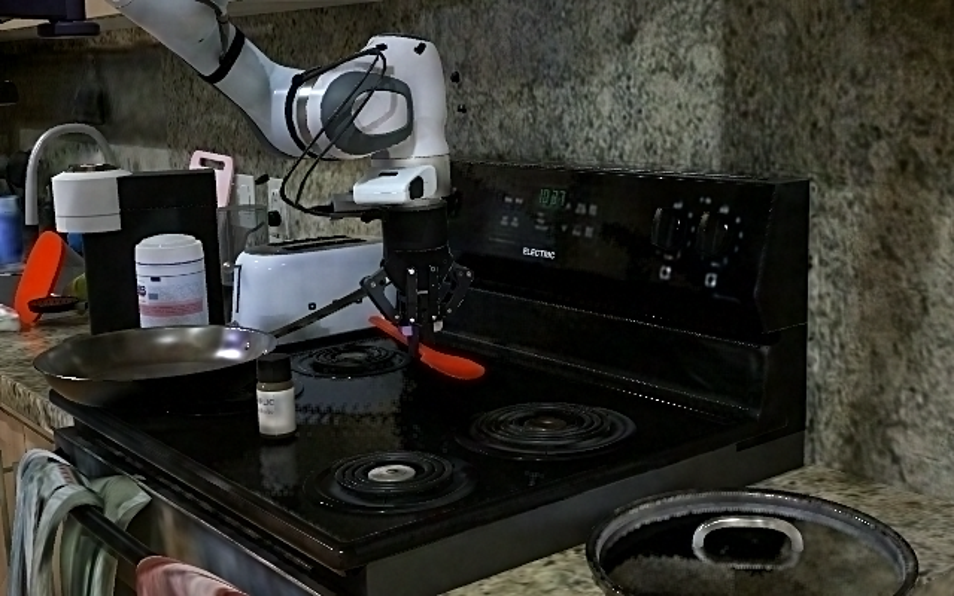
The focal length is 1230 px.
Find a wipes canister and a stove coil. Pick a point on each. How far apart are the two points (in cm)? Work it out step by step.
Wipes canister: at (158, 257), depth ≈ 192.7 cm
Stove coil: at (327, 361), depth ≈ 173.2 cm
Gap across the image ≈ 32.7 cm
Depth gap = 192.7 - 173.2 = 19.5 cm
Total distance = sqrt(gap across the image^2 + depth gap^2) = sqrt(32.7^2 + 19.5^2) = 38.1 cm
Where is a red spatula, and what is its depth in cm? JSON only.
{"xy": [447, 364], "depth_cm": 133.4}
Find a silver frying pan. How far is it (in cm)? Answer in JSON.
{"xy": [140, 367], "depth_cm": 171.8}
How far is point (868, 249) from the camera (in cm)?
134.7
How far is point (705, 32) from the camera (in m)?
1.486
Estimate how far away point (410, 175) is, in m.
1.313
